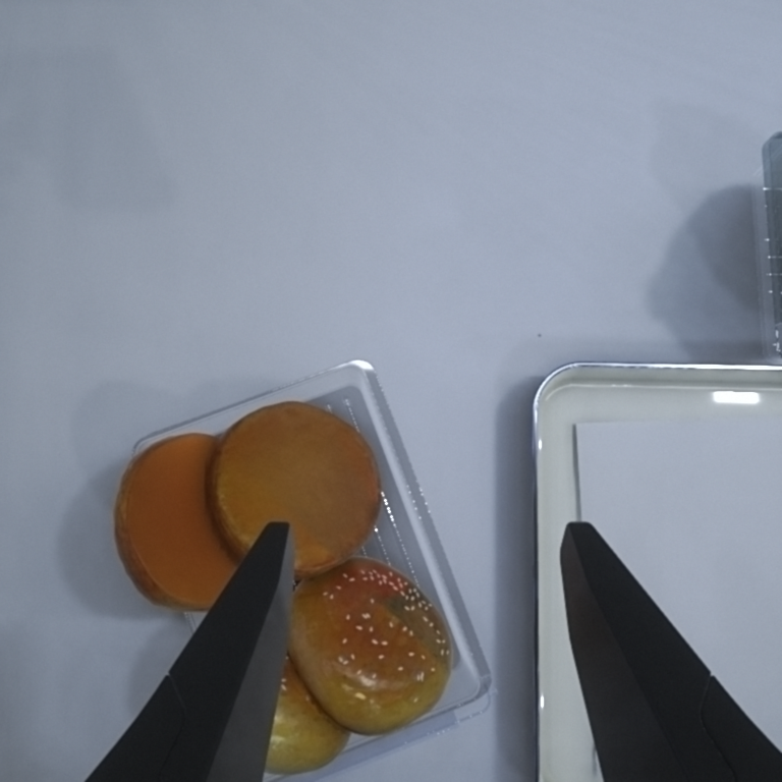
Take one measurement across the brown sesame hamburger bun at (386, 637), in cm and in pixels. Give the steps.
Real size ≈ 8.1 cm
Opposite edges: (301, 678), (439, 613)
Size in the image = sqrt((439 - 301)^2 + (678 - 613)^2) = 153 px
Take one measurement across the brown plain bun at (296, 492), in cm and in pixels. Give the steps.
Real size ≈ 9.6 cm
Opposite edges: (256, 410), (334, 567)
Size in the image = sqrt((334 - 256)^2 + (567 - 410)^2) = 175 px
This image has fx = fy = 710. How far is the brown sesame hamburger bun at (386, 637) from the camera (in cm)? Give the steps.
Depth = focal length * real size / size in the image = 710 * 8.1 / 153 = 37.6 cm
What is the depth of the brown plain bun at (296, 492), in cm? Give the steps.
Depth = focal length * real size / size in the image = 710 * 9.6 / 175 = 38.9 cm
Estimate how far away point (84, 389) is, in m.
0.433
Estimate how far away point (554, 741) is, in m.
0.410
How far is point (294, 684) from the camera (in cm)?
34.4
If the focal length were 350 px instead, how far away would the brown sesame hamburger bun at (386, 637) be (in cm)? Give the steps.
Depth = focal length * real size / size in the image = 350 * 8.1 / 153 = 18.5 cm
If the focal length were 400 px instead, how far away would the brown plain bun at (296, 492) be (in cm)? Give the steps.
Depth = focal length * real size / size in the image = 400 * 9.6 / 175 = 21.9 cm
